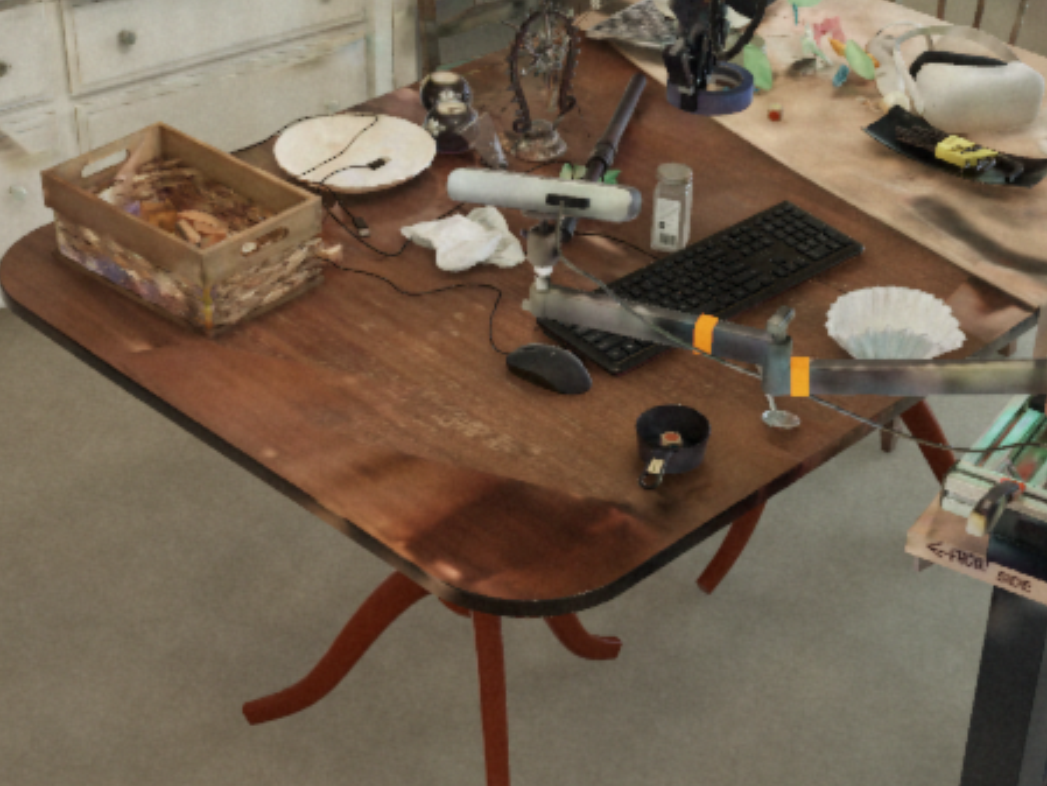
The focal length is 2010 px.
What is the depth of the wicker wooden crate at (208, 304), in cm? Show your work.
Physical span ≈ 35.3 cm
Edge pixels: (51, 167), (308, 289)
Span in the image = √((308 − 51)² + (289 − 167)²) = 284 px
Depth = focal length × physical span ÷ span in the image = 2010 × 35.3 ÷ 284 = 249.8 cm
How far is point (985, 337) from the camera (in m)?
2.437
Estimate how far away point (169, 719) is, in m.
2.938
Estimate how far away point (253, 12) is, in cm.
398.0
